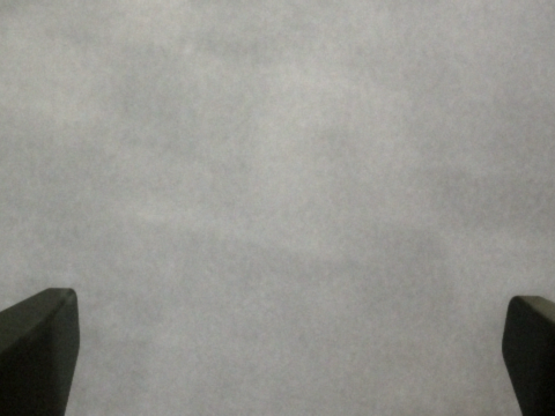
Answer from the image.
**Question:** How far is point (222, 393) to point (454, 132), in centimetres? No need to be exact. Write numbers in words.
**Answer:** nine centimetres

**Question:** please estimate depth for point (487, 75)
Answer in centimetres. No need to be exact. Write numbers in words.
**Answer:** eighteen centimetres

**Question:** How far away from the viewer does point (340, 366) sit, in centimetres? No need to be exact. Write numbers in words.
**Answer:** nineteen centimetres

